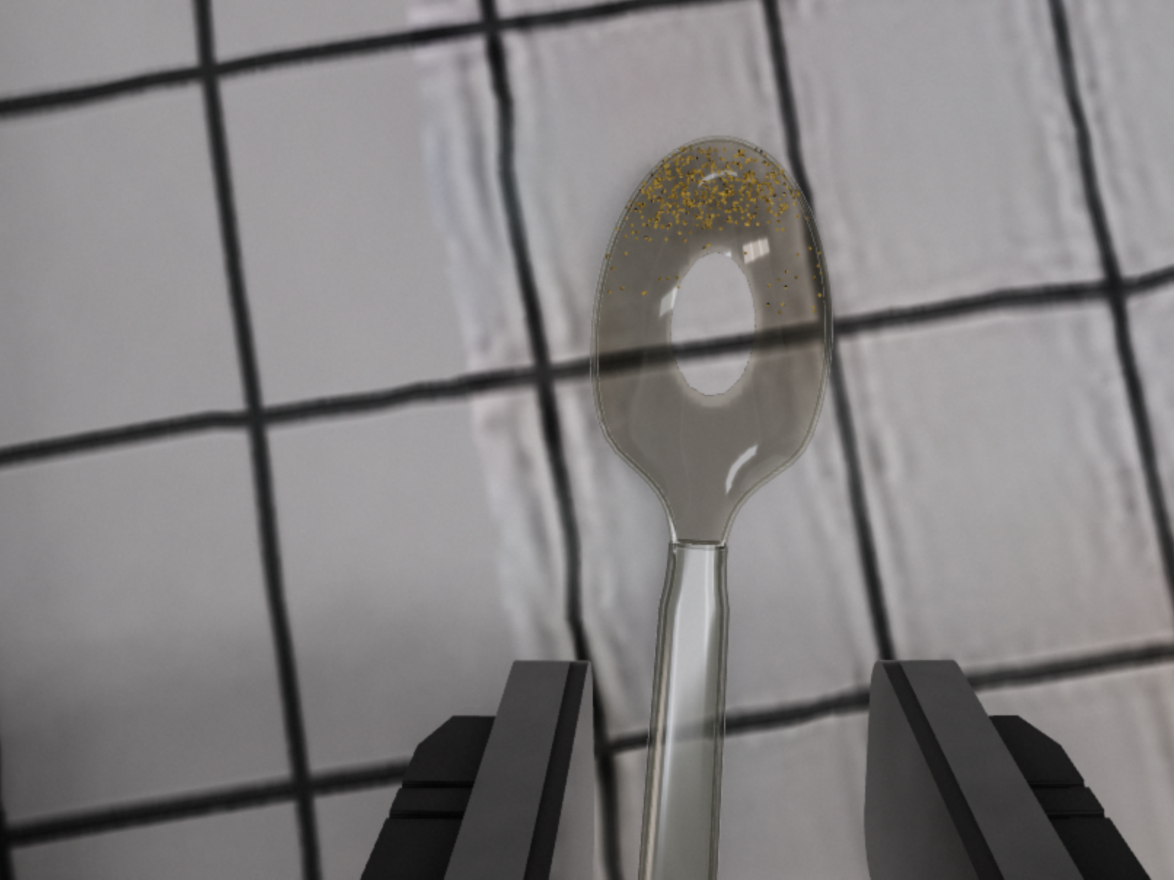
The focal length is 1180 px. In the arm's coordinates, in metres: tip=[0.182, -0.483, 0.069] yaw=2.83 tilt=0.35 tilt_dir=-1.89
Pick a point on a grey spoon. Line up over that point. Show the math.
Grey spoon: pixel (793, 344)
Spot straight below the gripper: (713, 715)
Error right in the image ~ 0.011 m
Error up in the image ~ 0.047 m
Image right, in the arm's axes = (cos(yaw), sin(yaw)) = (cos(2.83), sin(2.83)) = (-0.952, 0.307)
Image up, in the arm's axes = (-sin(yaw), cos(yaw)) = (-0.307, -0.952)
Move = error right * image right + error up * image up = 0.011 * (-0.952, 0.307) + 0.047 * (-0.307, -0.952) = (-0.025, -0.041) m
Goal = tip + move = (0.182, -0.483) + (-0.025, -0.041) = (0.157, -0.524) m
Length of the move = sqrt((-0.025)**2 + (-0.041)**2) = 0.048 m
Lined up before the move (within 0.02 m)? 0.048 >= 0.02, so no
